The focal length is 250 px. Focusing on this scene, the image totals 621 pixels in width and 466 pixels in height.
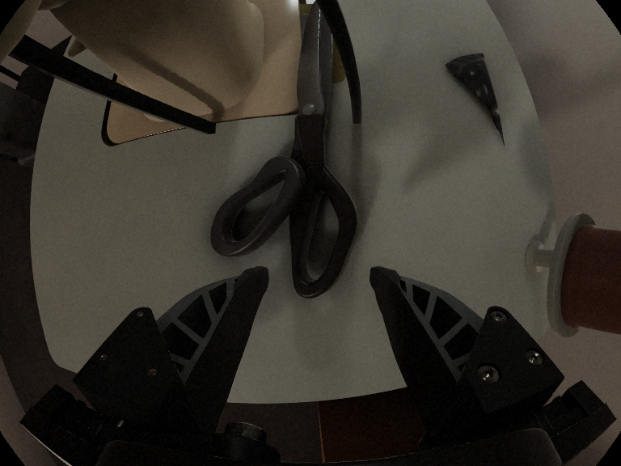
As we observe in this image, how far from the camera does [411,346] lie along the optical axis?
2.68 inches

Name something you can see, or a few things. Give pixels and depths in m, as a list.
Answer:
- scissors (302, 192): 0.142 m

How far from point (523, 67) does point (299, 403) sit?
1.265m

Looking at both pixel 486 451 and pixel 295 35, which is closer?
pixel 486 451

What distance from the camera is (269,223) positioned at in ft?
0.444

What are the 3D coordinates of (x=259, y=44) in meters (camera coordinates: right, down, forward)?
(-0.040, -0.149, 0.161)

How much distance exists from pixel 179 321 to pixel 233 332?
0.062 feet

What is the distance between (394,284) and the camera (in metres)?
0.089

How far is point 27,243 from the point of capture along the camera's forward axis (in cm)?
83.5

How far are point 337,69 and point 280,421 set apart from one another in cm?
122.0

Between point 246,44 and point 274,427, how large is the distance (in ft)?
4.157

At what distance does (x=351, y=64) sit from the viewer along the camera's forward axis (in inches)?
3.75

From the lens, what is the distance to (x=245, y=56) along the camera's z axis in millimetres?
142

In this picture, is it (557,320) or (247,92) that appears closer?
(557,320)

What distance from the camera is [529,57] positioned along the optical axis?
0.784 ft

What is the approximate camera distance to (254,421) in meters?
0.897

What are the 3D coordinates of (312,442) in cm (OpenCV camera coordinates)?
(0.9, 98.6, 90.9)

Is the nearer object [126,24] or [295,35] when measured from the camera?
[126,24]
